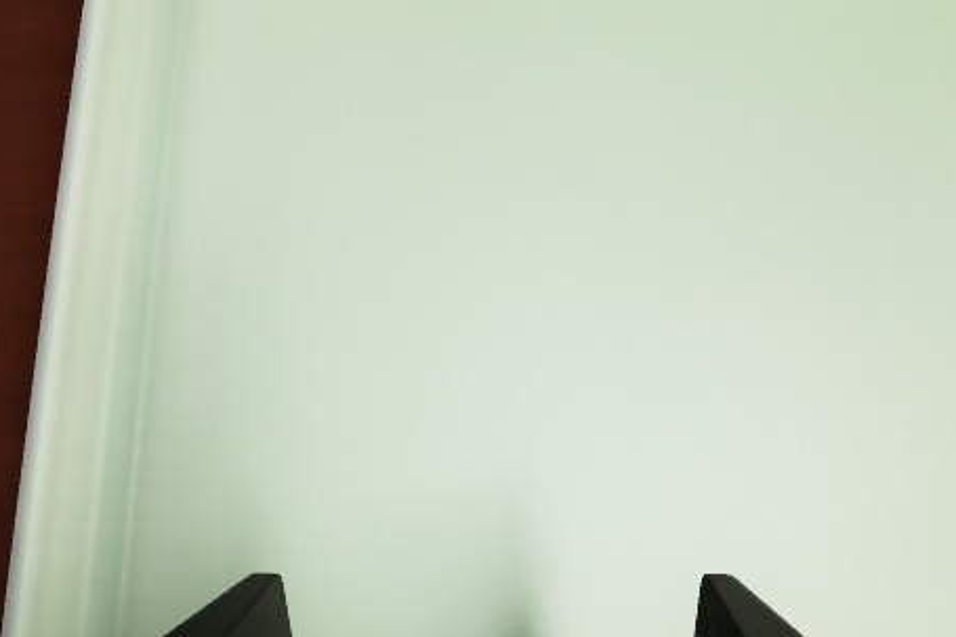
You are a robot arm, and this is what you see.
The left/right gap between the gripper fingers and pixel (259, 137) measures 4.8 cm left.
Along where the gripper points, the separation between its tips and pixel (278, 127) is 10.4 cm.
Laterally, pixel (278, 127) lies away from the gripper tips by 4.4 cm left.
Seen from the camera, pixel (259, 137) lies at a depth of 16.7 cm.
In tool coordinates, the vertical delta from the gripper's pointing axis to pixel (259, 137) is 2.5 cm up.
